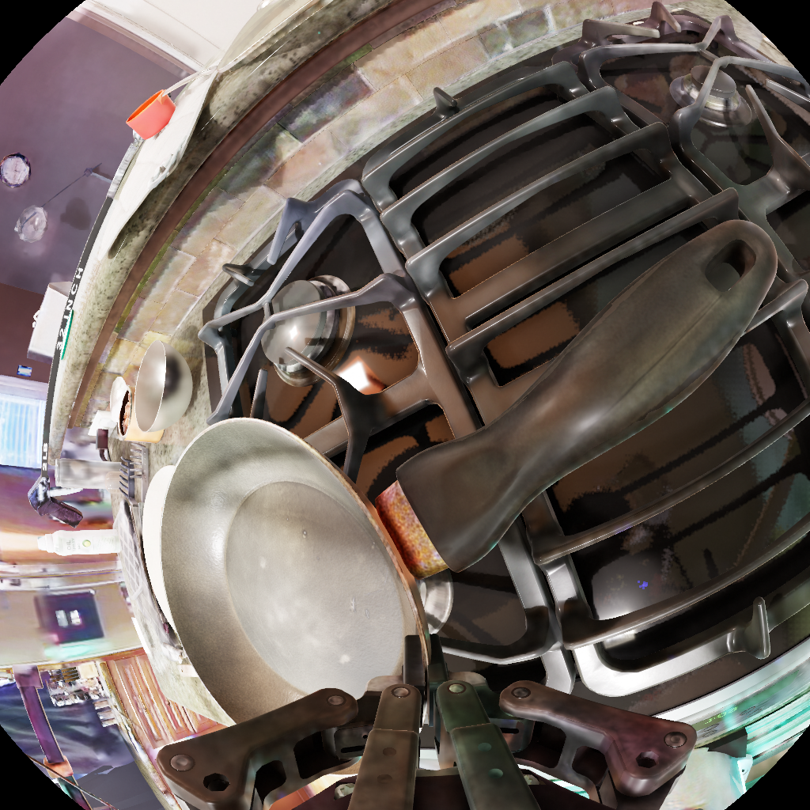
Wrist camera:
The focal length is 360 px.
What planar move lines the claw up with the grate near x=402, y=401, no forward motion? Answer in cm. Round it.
left by 1 and up by 12
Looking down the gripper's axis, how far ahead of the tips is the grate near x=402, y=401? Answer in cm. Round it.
9
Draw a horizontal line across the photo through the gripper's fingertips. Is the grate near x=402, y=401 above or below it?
above
